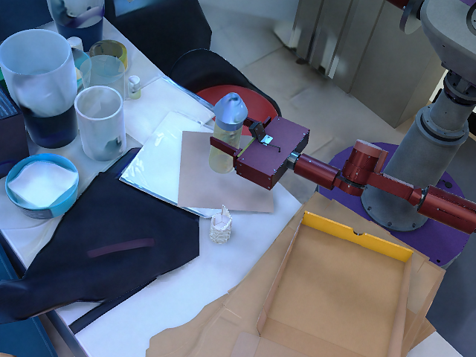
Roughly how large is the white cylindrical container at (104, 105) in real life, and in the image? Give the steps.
Actual size ≈ 17.2 cm
Opposite edges: (97, 85), (103, 161)
Size in pixels = √((103 − 97)² + (161 − 85)²) = 76 px
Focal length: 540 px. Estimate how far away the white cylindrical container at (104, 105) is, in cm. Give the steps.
Distance = focal length × actual size ÷ size in pixels = 540 × 17.2 ÷ 76 = 122.2 cm
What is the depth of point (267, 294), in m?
1.085
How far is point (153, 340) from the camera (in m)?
1.013
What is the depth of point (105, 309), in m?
1.038
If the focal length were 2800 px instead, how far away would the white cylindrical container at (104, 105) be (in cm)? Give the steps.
Distance = focal length × actual size ÷ size in pixels = 2800 × 17.2 ÷ 76 = 633.7 cm
